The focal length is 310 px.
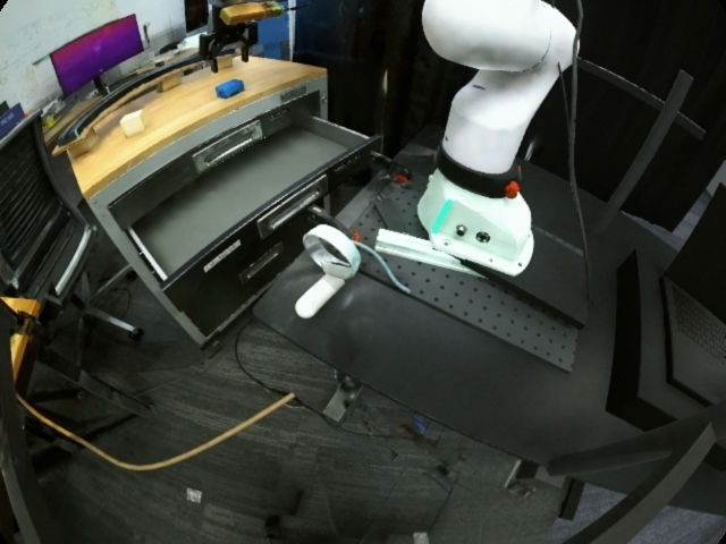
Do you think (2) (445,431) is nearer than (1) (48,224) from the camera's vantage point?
No

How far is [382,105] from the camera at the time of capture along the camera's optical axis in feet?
4.55

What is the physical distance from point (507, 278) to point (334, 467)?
87.8cm

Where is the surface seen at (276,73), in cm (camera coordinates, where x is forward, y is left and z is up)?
(73.1, 24.8, 57.0)

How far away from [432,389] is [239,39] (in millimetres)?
787

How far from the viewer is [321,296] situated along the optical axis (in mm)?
435

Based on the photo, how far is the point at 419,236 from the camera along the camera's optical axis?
1.778 feet

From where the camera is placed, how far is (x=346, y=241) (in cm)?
42.6

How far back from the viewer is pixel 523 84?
0.30m

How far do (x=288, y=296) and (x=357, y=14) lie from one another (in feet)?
4.18

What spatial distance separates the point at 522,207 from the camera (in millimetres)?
438

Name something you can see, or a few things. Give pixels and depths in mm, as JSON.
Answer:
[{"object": "hand controller", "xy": [330, 278], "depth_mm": 446}, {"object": "pale block", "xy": [131, 124], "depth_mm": 503}, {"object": "bright blue sponge", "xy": [230, 87], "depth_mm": 604}, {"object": "long curved strip", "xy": [169, 78], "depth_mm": 681}, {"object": "furniture", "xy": [145, 202], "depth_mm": 546}]

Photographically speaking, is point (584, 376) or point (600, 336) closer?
point (584, 376)

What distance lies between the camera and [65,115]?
106.7cm

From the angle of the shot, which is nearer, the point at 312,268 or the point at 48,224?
the point at 312,268

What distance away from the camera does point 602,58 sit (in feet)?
3.17

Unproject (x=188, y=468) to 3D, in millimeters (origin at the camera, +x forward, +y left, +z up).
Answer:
(848, 643, -727)

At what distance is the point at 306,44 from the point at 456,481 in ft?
6.23
